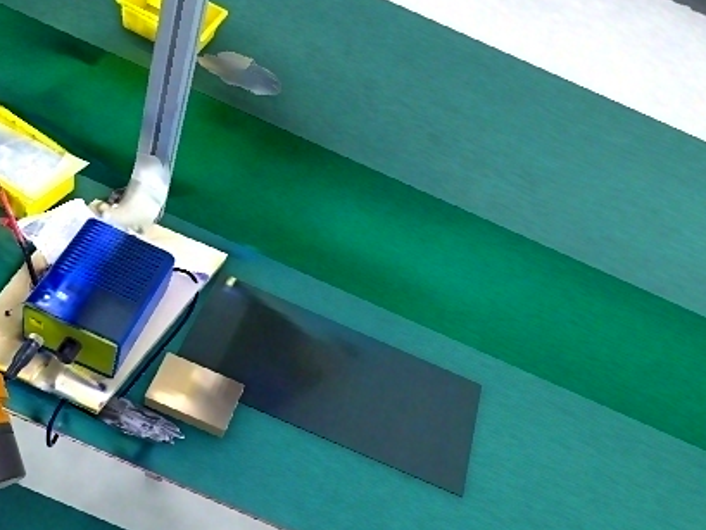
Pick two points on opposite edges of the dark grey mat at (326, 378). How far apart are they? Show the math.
Physical size: about 40.0 cm
Endpoints: (193, 321), (472, 442)
Size in pixels = sqrt((472 - 193)^2 + (442 - 321)^2) = 304 px
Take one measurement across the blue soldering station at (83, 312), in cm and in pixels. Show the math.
Physical size: about 12.6 cm
Endpoints: (38, 285), (134, 342)
Size in pixels = sqrt((134 - 38)^2 + (342 - 285)^2) = 112 px
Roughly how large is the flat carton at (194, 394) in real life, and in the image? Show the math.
Physical size: about 10.3 cm
Endpoints: (153, 377), (232, 411)
Size in pixels = sqrt((232 - 153)^2 + (411 - 377)^2) = 86 px
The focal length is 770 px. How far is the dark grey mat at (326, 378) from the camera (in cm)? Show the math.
Depth = focal length * physical size / size in pixels = 770 * 40.0 / 304 = 101.3 cm
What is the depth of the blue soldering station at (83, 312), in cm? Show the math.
Depth = focal length * physical size / size in pixels = 770 * 12.6 / 112 = 86.6 cm
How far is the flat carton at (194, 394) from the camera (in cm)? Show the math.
Depth = focal length * physical size / size in pixels = 770 * 10.3 / 86 = 92.2 cm
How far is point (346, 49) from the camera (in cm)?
146.8
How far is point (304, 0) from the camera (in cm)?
152.7
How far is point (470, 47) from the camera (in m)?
1.60
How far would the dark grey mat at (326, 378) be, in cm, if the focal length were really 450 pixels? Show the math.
Depth = focal length * physical size / size in pixels = 450 * 40.0 / 304 = 59.2 cm
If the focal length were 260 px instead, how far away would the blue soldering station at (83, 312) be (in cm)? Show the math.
Depth = focal length * physical size / size in pixels = 260 * 12.6 / 112 = 29.2 cm
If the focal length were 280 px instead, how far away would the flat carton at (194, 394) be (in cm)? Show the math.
Depth = focal length * physical size / size in pixels = 280 * 10.3 / 86 = 33.5 cm
